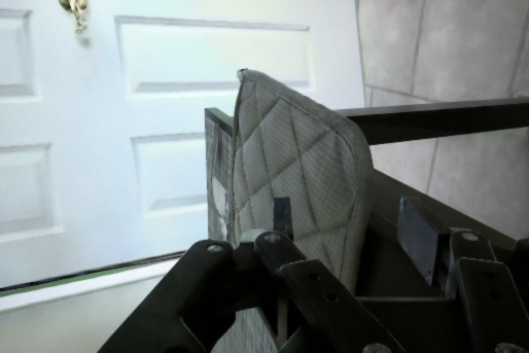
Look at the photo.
the surface at column 393, row 215 depth: 26 cm
TCP to the surface at column 253, row 196 along tool axis: 16 cm
the surface at column 393, row 215 lateral offset from jaws: right: 5 cm
gripper tip distance to the surface at column 258, row 152: 16 cm
